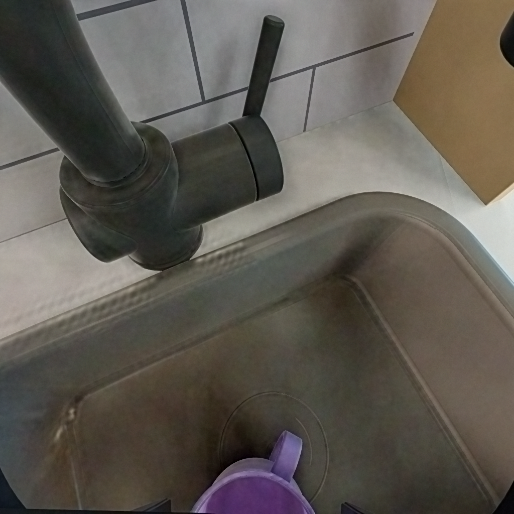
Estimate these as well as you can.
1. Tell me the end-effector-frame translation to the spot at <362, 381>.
You'd move 58 mm to the right, 29 mm up and 49 mm forward.
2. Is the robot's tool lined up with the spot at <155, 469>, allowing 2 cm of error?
No.
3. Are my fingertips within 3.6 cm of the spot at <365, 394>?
No.
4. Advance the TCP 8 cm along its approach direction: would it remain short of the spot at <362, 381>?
No.
